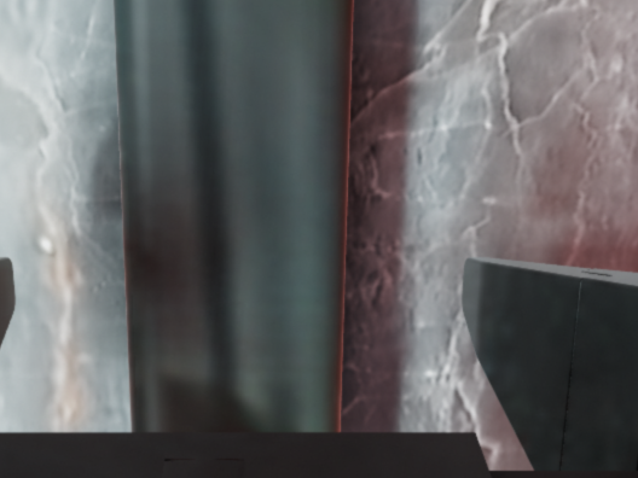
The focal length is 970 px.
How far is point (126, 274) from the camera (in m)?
0.182
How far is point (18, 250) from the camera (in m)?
0.208
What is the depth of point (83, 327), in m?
0.214
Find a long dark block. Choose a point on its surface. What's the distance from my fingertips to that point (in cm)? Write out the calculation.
Where the fingertips would meet: at (238, 276), depth ≈ 18.6 cm
Long dark block: at (227, 246), depth ≈ 17.6 cm
Forward = object depth - fingertip depth = 17.6 - 18.6 = -1.0 cm
Right of the fingertips ≈ -0.2 cm
Down from the fingertips ≈ -0.7 cm
Total distance = sqrt(forward^2 + right^2 + down^2) = sqrt((-1.0)^2 + (-0.2)^2 + (-0.7)^2) = 1.2 cm
